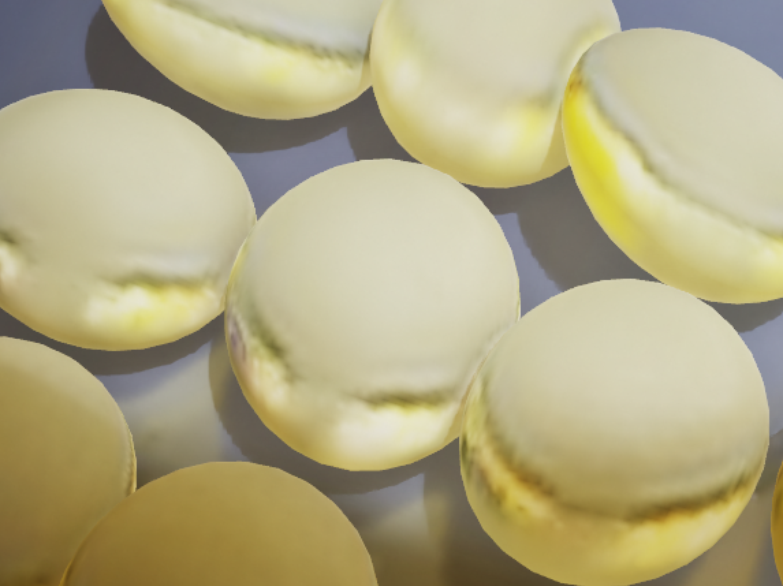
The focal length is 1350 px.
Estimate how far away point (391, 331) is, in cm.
18.1
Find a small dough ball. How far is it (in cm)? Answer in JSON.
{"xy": [77, 198], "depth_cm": 19.0}
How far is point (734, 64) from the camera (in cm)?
19.7
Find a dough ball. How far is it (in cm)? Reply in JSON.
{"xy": [252, 568], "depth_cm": 16.5}
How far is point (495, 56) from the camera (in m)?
0.198
